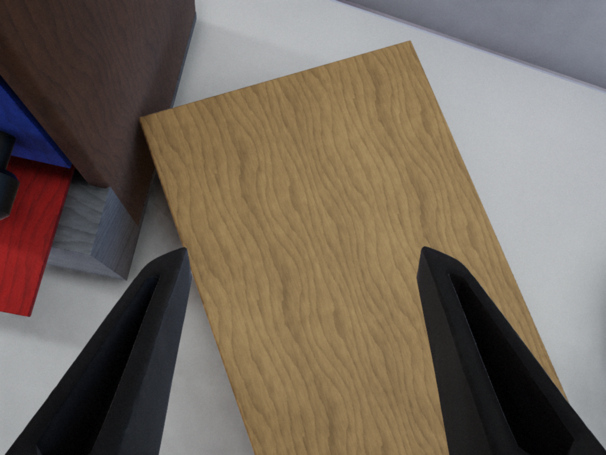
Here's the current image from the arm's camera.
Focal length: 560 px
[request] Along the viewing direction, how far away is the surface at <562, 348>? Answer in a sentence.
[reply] It's 36.0cm away.
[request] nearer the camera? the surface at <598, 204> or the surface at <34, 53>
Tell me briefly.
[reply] The surface at <34, 53>, by the look of it.
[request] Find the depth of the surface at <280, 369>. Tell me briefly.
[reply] Maybe 25.4cm.
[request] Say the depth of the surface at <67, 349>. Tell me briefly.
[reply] 31.8cm or so.
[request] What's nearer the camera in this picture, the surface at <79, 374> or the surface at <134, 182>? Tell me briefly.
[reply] The surface at <79, 374>, it seems.
